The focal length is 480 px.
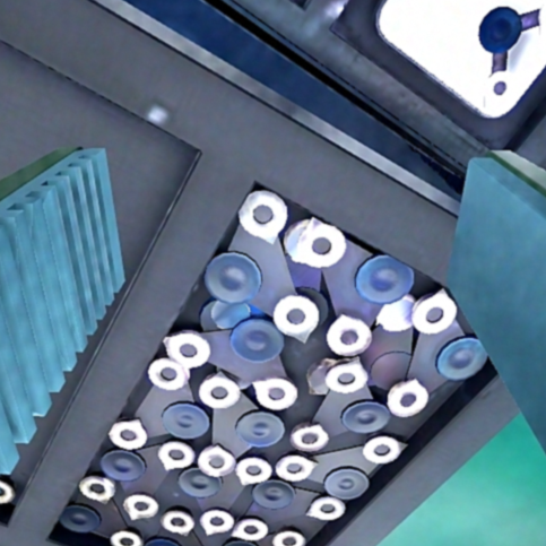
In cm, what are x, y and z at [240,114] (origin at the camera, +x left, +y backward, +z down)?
(0.8, -11.9, -4.0)

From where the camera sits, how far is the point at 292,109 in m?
0.132

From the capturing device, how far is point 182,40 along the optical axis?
12.9 centimetres

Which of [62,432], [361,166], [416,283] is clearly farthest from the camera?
[62,432]

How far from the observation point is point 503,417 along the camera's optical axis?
16.7 cm

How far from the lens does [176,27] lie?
0.822m

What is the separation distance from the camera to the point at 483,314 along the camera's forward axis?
69 mm

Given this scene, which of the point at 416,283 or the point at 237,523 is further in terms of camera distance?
the point at 237,523

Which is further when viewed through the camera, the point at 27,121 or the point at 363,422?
the point at 363,422

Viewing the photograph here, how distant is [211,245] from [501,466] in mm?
171

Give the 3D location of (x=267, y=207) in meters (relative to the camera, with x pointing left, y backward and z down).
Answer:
(0.002, -0.137, -0.019)

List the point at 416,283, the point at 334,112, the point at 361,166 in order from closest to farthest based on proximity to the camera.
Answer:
the point at 361,166 < the point at 416,283 < the point at 334,112

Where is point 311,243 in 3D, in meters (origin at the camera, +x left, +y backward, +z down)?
(-0.011, -0.138, -0.009)

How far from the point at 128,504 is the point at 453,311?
0.486ft

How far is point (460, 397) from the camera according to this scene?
16.9cm

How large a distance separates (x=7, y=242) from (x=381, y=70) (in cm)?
18.3

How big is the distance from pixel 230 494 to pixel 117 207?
126mm

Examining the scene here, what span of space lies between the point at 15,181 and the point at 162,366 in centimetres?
11.4

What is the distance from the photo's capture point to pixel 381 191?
128 mm

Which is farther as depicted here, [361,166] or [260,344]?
[260,344]

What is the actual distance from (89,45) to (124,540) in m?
0.196

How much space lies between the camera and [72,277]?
0.064 metres

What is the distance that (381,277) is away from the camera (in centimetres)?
14.4
